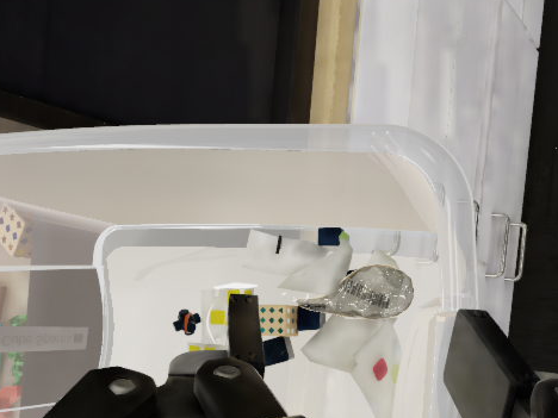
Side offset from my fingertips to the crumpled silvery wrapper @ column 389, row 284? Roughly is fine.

Measured left/right from the fingertips, the crumpled silvery wrapper sits 10 cm to the right.

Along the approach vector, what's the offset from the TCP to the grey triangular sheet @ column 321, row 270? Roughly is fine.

The approach depth from the fingertips to the grey triangular sheet @ column 321, row 270 is about 40 cm.

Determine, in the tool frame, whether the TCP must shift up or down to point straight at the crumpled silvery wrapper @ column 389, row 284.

To aim directly at the crumpled silvery wrapper @ column 389, row 284, the end effector must shift, in its own frame, down.

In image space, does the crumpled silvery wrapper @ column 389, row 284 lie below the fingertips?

No.

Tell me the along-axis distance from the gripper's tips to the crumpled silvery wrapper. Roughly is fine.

Projected onto the approach axis, the distance from the fingertips to the crumpled silvery wrapper comes to 37 cm.

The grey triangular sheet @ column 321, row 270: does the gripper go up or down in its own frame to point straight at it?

To aim directly at the grey triangular sheet @ column 321, row 270, the end effector must shift, in its own frame, down.

